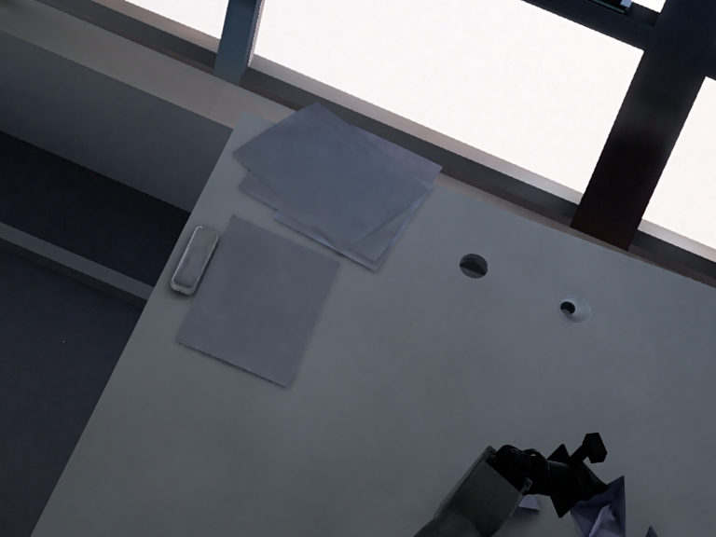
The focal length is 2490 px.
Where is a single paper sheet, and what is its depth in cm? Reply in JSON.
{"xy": [239, 291], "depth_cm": 432.9}
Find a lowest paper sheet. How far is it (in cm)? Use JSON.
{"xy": [414, 165], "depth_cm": 454.7}
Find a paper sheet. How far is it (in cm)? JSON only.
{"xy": [380, 237], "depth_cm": 444.1}
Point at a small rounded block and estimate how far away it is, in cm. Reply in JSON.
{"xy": [203, 235], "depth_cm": 436.0}
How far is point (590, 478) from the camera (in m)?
4.034
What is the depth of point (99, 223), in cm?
523.2
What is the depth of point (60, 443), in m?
4.928
